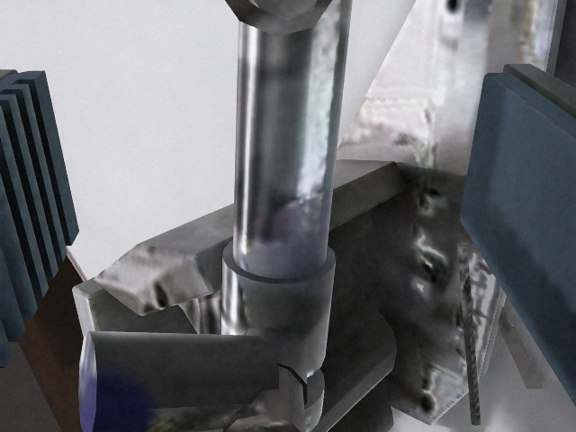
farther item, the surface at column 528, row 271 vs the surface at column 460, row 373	the surface at column 460, row 373
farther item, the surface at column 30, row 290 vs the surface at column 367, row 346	the surface at column 367, row 346
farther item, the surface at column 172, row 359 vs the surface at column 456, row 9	the surface at column 456, row 9
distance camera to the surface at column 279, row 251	8.0 centimetres
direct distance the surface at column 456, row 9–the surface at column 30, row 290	8.8 centimetres
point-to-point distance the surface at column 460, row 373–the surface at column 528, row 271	8.3 centimetres
